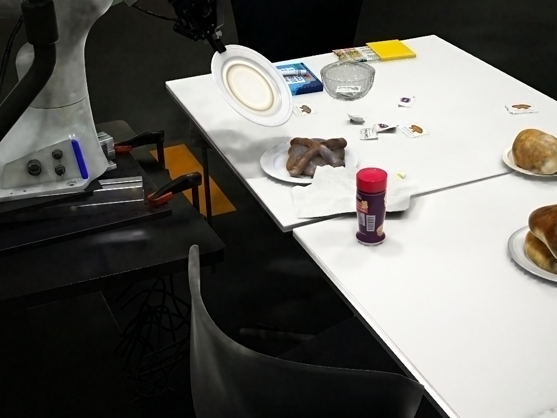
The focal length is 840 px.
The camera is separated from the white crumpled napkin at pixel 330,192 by 1.5 m.
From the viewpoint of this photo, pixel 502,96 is 1.9 m away.
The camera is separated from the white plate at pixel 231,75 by 1.6 m.
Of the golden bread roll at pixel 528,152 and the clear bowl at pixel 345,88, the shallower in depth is the golden bread roll.
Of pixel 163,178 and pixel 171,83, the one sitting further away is pixel 171,83.
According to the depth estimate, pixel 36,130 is 1.4 m from the camera.
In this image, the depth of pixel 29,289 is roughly 1.3 m.
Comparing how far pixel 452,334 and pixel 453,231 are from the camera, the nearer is pixel 452,334.
